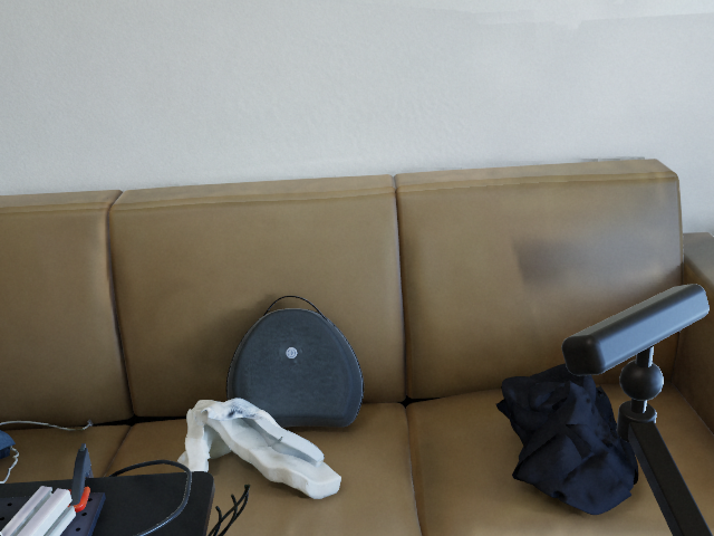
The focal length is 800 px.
From the dark grey case @ (x=306, y=348) to the spot at (x=167, y=32) it is 69 cm.
For the dark navy clothing @ (x=559, y=447) versus the cable @ (x=115, y=474), closer to the camera is the cable.
The off-white cloth @ (x=214, y=438) sits 149 cm from the camera.
The off-white cloth @ (x=214, y=438) and the spot at (x=280, y=505) are 20 cm apart.
Relative to the camera, the dark grey case @ (x=306, y=348) sits at a depth of 155 cm.
The depth of the spot at (x=167, y=32) is 161 cm.
From the lens, the spot at (x=470, y=132) is about 171 cm away.
The distance between the lens and the spot at (x=413, y=58) is 164 cm.
